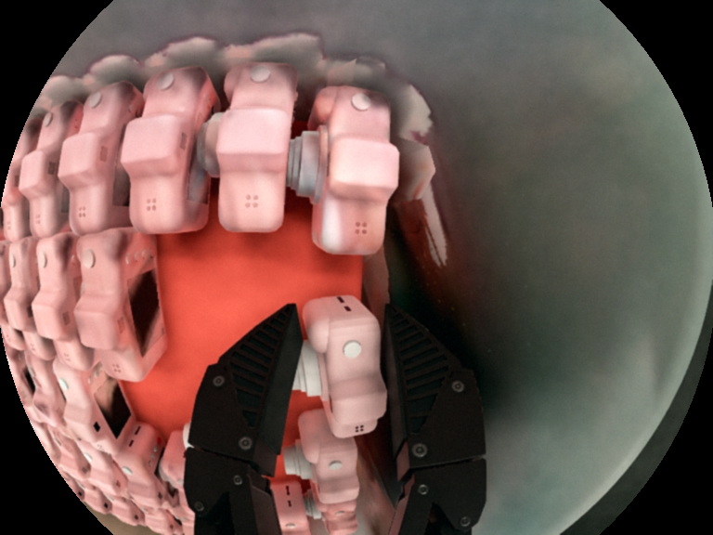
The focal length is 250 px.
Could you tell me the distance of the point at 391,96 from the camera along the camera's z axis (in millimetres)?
102

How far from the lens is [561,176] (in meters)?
0.058

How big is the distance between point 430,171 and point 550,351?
9.6 centimetres

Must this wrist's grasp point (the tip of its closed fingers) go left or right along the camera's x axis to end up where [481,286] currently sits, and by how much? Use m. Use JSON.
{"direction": "right", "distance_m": 0.058}

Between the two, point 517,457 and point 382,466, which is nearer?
point 517,457

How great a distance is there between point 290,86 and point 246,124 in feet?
0.100

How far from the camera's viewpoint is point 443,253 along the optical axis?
0.366ft

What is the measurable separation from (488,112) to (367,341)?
11.2 cm

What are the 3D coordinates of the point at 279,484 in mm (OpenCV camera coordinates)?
(-74, 208, 167)

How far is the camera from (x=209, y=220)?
0.424 ft

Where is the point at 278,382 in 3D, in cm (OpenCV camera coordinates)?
(-2.9, 4.3, 8.3)

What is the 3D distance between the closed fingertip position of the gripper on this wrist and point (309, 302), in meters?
0.029

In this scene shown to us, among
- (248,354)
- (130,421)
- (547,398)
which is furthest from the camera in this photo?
(130,421)

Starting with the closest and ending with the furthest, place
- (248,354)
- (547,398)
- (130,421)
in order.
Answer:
1. (547,398)
2. (248,354)
3. (130,421)

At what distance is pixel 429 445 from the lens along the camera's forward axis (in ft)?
0.191

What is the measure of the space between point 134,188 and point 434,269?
0.470 feet

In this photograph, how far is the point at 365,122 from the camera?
0.312ft

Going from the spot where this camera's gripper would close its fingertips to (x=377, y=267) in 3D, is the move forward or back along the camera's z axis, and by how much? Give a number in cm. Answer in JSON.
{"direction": "forward", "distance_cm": 4.2}

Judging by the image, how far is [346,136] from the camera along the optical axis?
0.088m

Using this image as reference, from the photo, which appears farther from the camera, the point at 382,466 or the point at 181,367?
the point at 382,466

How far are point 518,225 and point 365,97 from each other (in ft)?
0.267

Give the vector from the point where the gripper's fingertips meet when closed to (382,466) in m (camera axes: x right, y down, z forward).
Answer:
(0.029, 0.136, 0.035)

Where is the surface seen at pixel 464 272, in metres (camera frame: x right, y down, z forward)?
(0.047, 0.002, 0.100)

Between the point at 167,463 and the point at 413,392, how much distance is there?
0.180 m

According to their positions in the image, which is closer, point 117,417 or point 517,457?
point 517,457

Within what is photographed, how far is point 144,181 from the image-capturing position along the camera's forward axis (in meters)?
0.072

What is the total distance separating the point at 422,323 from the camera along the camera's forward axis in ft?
0.411
